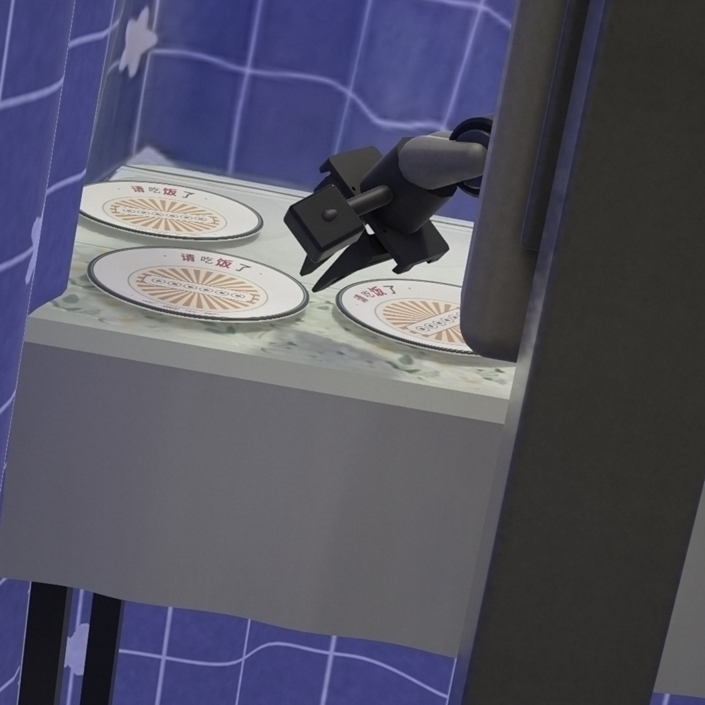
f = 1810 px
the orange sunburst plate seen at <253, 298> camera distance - 1.46 m
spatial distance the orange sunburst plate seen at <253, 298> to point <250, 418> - 0.14 m
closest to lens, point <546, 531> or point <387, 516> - Point <546, 531>
